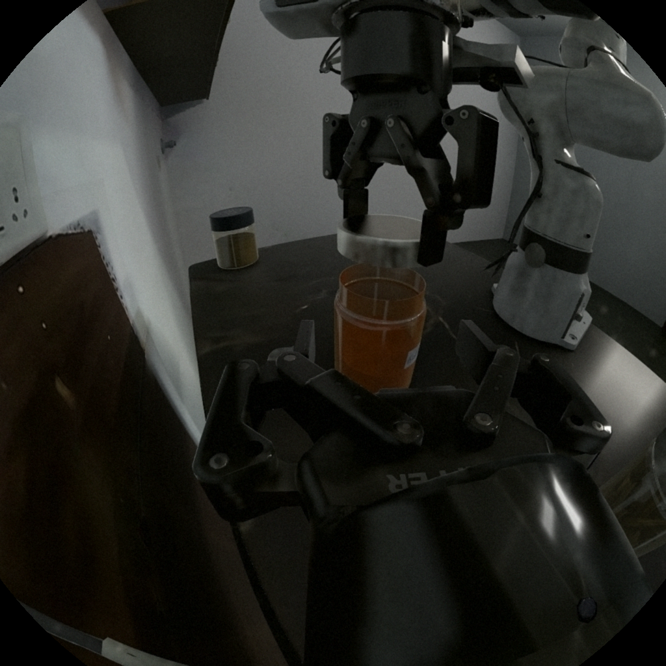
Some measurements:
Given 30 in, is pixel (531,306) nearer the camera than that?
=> Yes
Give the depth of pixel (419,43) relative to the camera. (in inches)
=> 3.7
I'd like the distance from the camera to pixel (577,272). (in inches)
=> 10.8
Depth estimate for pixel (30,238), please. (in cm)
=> 16.4
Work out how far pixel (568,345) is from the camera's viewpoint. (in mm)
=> 313
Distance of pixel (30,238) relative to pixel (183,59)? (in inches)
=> 42.2
